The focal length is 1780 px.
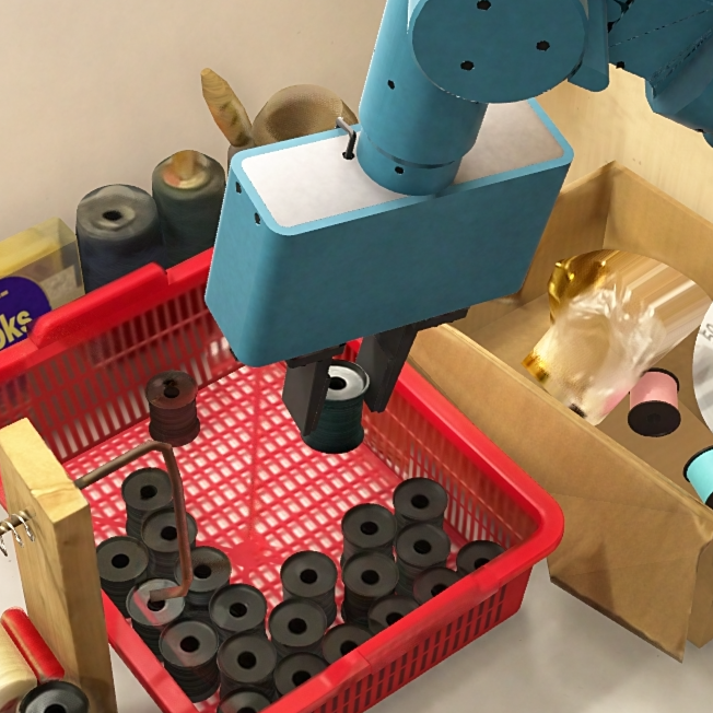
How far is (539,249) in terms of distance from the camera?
106.1 cm

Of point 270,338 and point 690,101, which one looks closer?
point 690,101

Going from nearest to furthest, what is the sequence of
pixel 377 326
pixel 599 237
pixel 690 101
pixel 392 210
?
pixel 690 101 → pixel 392 210 → pixel 377 326 → pixel 599 237

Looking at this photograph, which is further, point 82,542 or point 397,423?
point 397,423

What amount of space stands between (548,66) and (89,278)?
509 mm

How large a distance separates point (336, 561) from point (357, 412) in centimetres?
16.5

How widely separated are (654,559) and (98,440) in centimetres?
33.2

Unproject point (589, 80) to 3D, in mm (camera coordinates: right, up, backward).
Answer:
(74, 87, -562)

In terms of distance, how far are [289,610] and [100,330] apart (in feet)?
0.633

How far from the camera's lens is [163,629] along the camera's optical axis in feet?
2.986

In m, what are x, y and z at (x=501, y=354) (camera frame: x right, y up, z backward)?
(0.086, 0.001, -1.058)

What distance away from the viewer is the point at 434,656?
3.010 ft

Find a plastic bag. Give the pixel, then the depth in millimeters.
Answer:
(629, 327), 972 millimeters

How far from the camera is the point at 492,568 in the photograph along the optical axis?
866 millimetres

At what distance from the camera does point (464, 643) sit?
0.935m

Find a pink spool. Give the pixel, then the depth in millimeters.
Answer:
[651,411], 977 millimeters

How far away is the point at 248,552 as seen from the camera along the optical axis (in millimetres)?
978

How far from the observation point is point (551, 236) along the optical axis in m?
1.060

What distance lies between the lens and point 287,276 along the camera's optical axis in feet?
2.290
